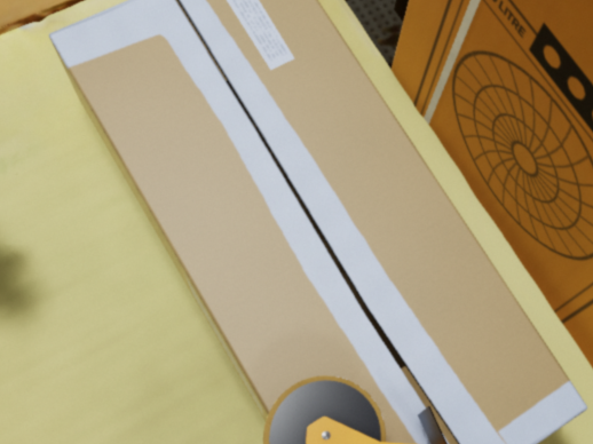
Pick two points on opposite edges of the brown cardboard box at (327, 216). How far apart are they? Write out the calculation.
Physical span ≈ 26.4 cm
Edge pixels: (197, 304), (421, 155)
Apparent span = √((421 - 197)² + (304 - 155)²) = 269 px
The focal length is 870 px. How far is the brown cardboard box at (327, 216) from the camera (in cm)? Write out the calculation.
Distance from the camera = focal length · physical span / apparent span = 870 · 26.4 / 269 = 85.4 cm
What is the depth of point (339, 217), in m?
0.85
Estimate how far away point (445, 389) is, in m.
0.82
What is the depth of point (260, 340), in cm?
80.5
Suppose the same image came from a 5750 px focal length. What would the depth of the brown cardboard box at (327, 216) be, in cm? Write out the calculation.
Distance from the camera = focal length · physical span / apparent span = 5750 · 26.4 / 269 = 564.3 cm
